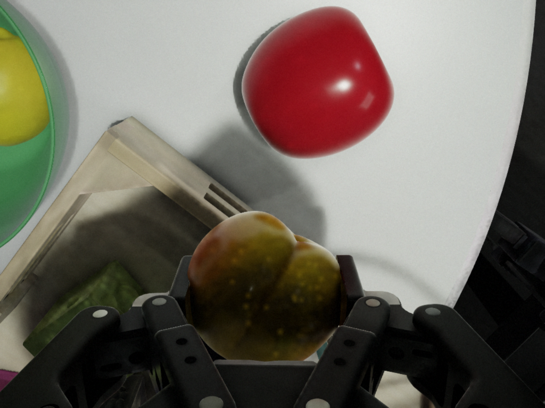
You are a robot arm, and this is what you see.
Is the pointing axis of your fingers within 4.2 cm of the red fruit located at (x=335, y=71)? Answer yes or no.
No
What is the remaining forward travel for the fingers to reach the red fruit located at (x=335, y=71)?
4.5 cm
